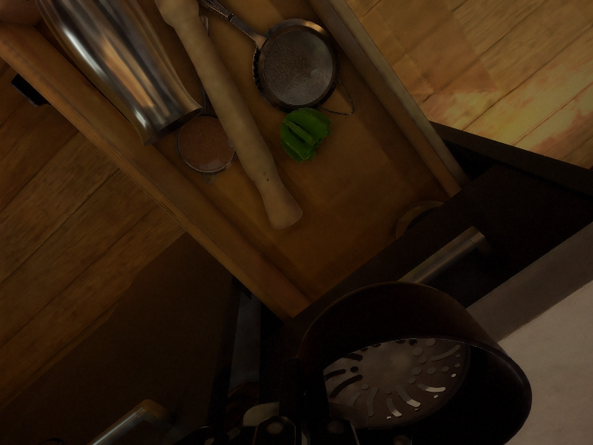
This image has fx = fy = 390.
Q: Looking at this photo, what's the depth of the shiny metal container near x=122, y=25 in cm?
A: Measured from the camera, the shiny metal container near x=122, y=25 is 35.3 cm away.
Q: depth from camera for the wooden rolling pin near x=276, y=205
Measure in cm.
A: The depth of the wooden rolling pin near x=276, y=205 is 46.6 cm.
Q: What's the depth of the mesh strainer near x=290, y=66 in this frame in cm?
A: In this image, the depth of the mesh strainer near x=290, y=66 is roughly 39.4 cm.
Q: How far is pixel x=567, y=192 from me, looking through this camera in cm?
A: The depth of pixel x=567, y=192 is 30.1 cm.
